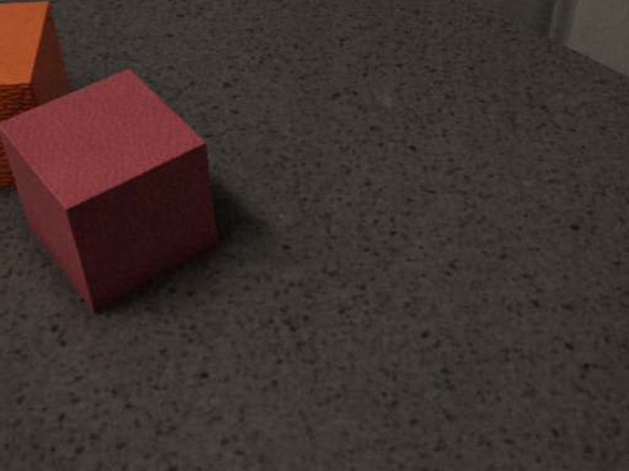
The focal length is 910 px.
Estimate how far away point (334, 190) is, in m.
0.421
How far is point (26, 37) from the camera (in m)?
0.401
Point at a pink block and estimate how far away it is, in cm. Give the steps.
Position in the image: (134, 182)
Opposite edges: (77, 90), (157, 279)
Span in the image = √((157 − 77)² + (279 − 90)²) = 205 px
True span ≈ 8.4 cm
Distance from the camera = focal length × true span ÷ span in the image = 910 × 8.4 ÷ 205 = 37.3 cm
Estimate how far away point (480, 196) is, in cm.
41.8
